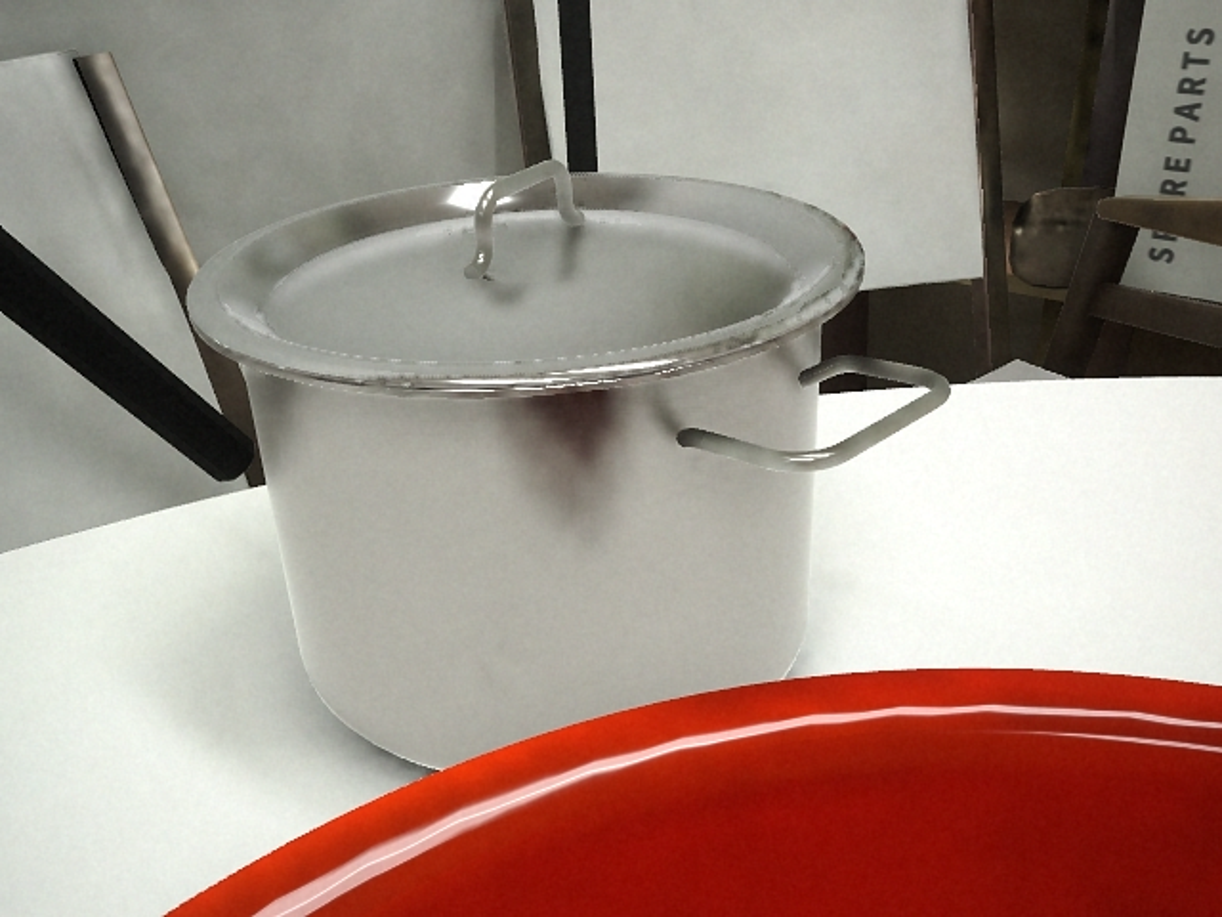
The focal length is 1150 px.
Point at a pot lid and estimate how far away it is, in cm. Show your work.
Position in the image: (432, 297)
Edge pixels: (189, 312), (857, 238)
Span in the image = √((857 - 189)² + (312 - 238)²) = 672 px
Physical span ≈ 9.6 cm
Distance = focal length · physical span / span in the image = 1150 · 9.6 / 672 = 16.4 cm
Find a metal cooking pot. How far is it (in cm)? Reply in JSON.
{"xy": [468, 646], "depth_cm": 15.6}
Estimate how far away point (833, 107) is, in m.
1.062
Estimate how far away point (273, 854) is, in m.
0.084
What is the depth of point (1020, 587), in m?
0.211
